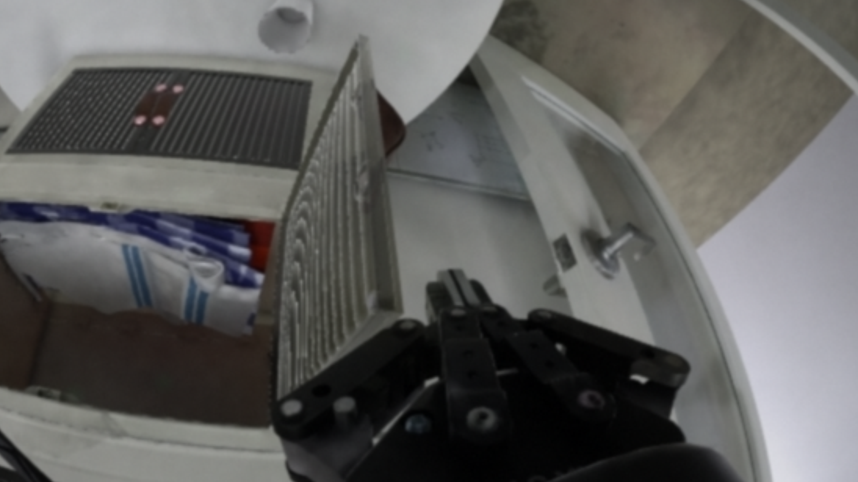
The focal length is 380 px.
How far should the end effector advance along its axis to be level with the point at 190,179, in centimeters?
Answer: 21.5 centimeters
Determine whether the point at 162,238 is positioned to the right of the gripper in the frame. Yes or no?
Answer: no
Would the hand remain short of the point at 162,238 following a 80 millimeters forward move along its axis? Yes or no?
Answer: yes
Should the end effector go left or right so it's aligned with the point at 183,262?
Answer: left
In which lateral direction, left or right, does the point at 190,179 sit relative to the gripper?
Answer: left
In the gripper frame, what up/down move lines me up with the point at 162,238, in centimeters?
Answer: down 2.8 centimeters
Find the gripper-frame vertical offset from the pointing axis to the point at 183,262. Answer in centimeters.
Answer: down 5.8 centimeters
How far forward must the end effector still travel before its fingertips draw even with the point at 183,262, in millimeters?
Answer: 210 millimeters
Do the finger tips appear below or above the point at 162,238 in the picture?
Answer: below
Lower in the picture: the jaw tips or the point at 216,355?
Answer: the point at 216,355
